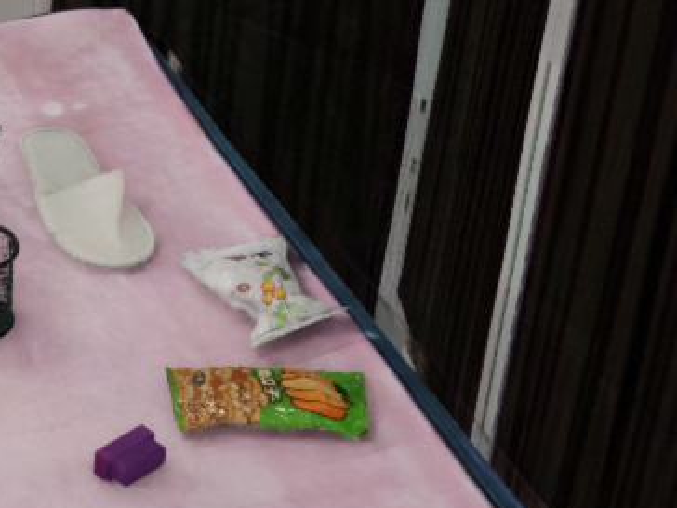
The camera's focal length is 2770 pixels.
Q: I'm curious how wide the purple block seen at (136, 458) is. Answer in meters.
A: 0.04 metres
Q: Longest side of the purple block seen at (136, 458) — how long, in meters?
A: 0.06 metres
